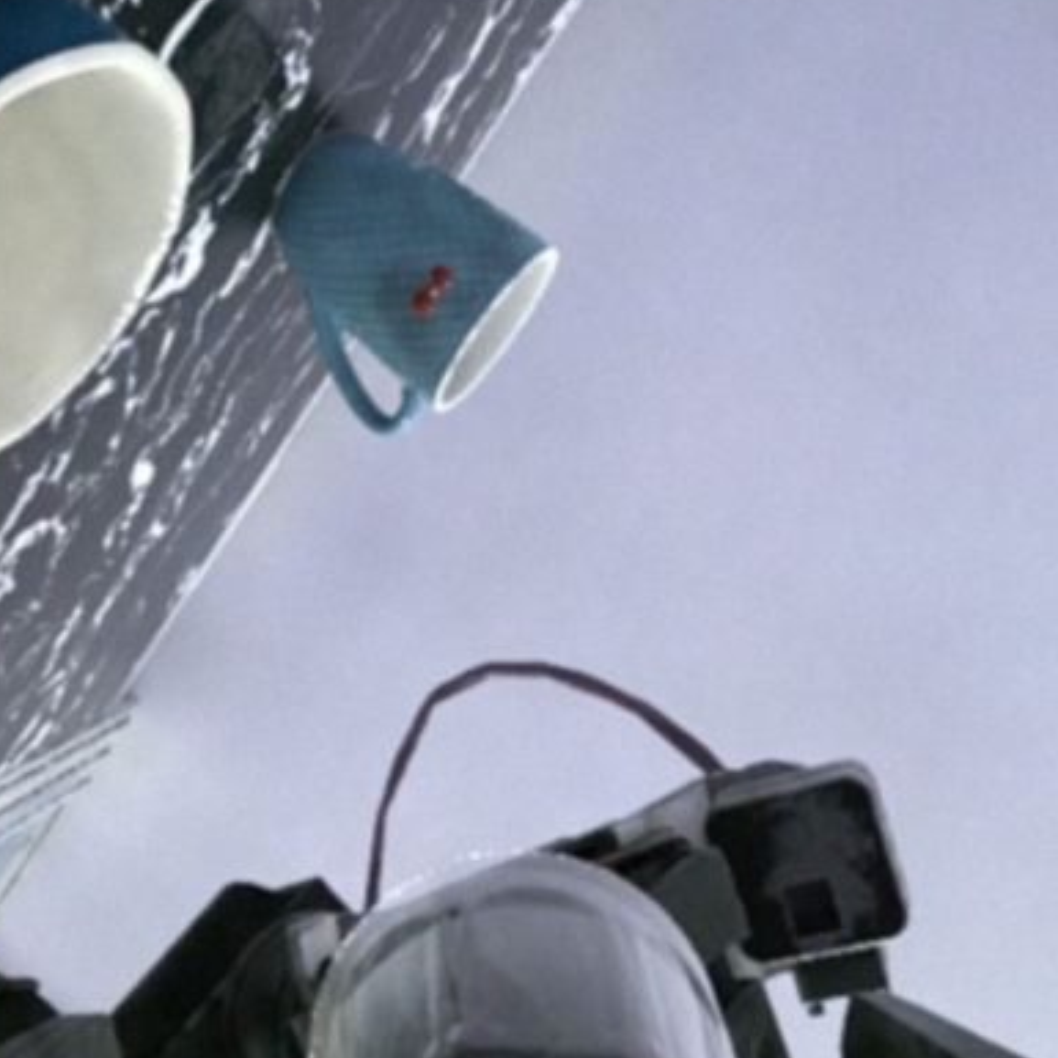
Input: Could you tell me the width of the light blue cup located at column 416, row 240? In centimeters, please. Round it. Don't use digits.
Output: twelve centimetres
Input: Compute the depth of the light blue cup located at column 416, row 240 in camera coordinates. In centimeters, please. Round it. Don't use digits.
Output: fifty-one centimetres
